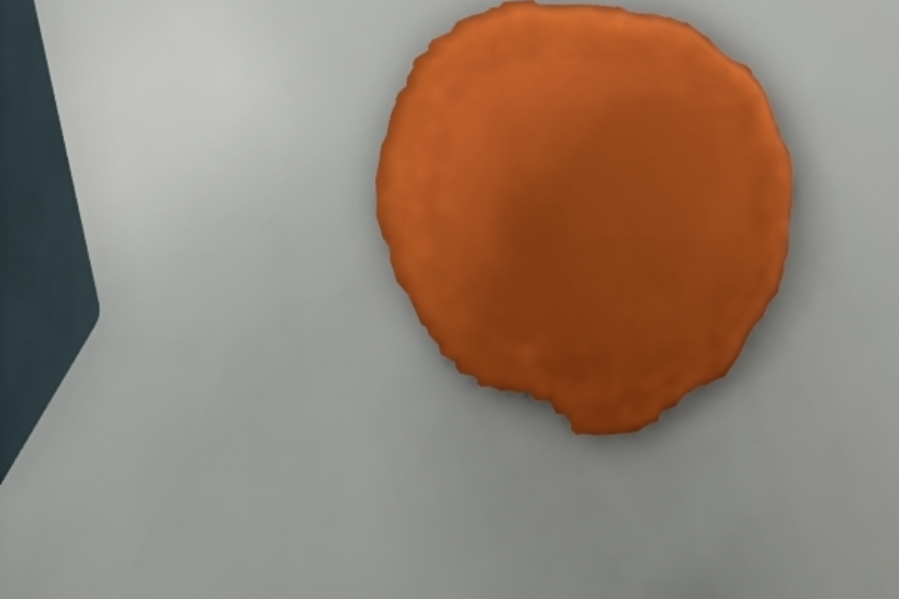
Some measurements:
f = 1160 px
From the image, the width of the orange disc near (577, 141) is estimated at 5 centimetres.
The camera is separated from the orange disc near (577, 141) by 12 centimetres.
